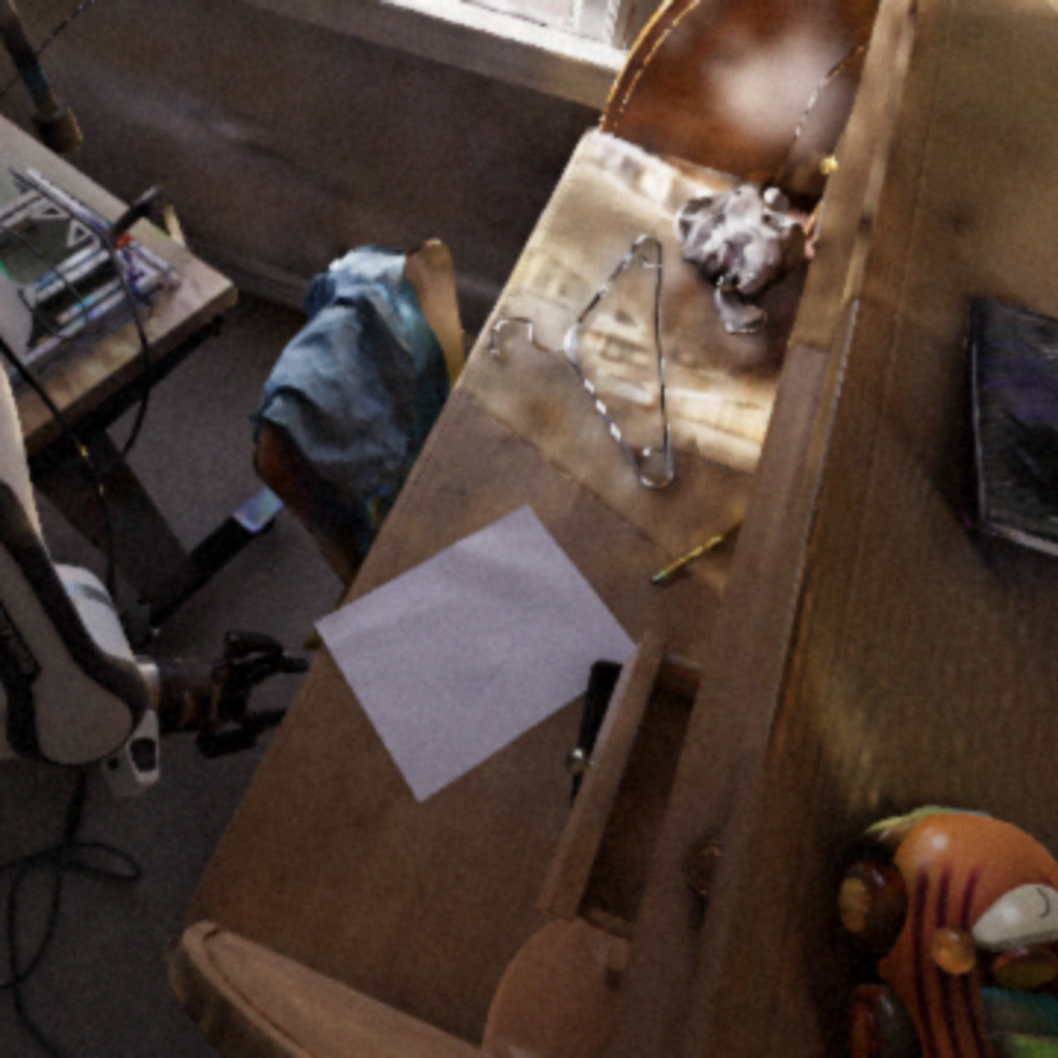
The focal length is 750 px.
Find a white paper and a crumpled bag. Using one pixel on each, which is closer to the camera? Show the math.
White paper: pixel (465, 680), depth ~ 78.8 cm
Crumpled bag: pixel (762, 245), depth ~ 98.5 cm
Comparison: 78.8 < 98.5
Closer to the camera: white paper
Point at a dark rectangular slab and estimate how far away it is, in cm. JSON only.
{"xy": [1015, 451], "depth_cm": 41.1}
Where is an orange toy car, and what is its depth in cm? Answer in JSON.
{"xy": [1038, 965], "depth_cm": 26.9}
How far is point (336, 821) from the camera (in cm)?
72.0
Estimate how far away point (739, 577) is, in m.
0.460
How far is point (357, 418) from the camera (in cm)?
92.8
